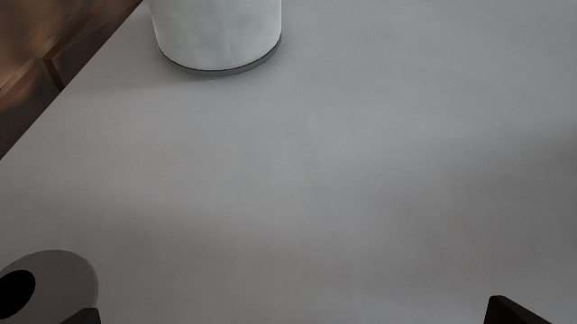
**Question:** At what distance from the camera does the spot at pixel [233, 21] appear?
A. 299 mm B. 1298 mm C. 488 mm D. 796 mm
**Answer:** A

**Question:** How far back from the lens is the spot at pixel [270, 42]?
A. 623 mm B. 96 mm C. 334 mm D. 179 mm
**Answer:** C

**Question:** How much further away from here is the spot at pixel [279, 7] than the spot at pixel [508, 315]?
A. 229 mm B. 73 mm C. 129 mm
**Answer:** A

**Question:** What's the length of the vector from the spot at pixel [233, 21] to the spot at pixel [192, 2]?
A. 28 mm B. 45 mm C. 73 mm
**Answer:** A

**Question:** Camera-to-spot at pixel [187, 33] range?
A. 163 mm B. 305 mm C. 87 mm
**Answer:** B

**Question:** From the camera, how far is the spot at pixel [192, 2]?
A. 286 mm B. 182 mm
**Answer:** A

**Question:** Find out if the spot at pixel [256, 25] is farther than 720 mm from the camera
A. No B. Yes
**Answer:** A

